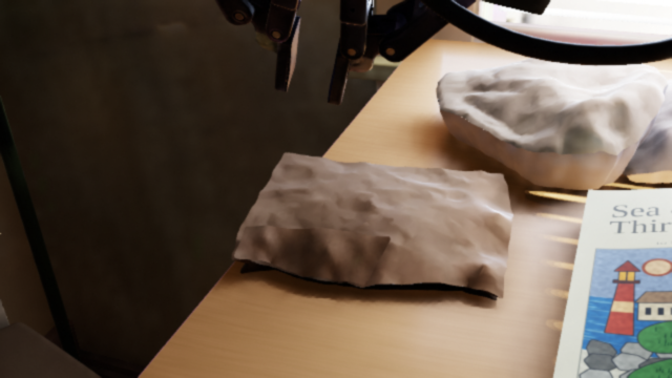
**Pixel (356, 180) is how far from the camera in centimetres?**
46.4 centimetres.

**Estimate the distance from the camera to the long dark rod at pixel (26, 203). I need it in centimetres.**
92.2 centimetres.

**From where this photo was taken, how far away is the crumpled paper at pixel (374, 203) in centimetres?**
43.8 centimetres.

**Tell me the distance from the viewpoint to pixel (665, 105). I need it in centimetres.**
51.3 centimetres.

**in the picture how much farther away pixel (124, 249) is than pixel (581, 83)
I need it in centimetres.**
65.9 centimetres.

